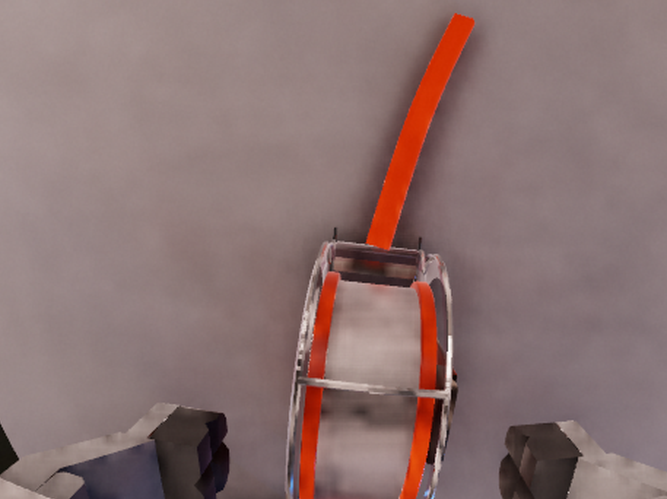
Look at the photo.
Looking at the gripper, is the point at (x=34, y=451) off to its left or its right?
Left.

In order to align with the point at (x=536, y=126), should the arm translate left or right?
Right.

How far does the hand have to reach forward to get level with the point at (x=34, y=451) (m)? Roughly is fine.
Approx. 0.04 metres.

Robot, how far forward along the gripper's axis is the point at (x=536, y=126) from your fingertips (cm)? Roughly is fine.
Approx. 4 centimetres.

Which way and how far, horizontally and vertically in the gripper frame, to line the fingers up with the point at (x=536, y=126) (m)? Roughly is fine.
0.05 metres to the right, 0.07 metres up.

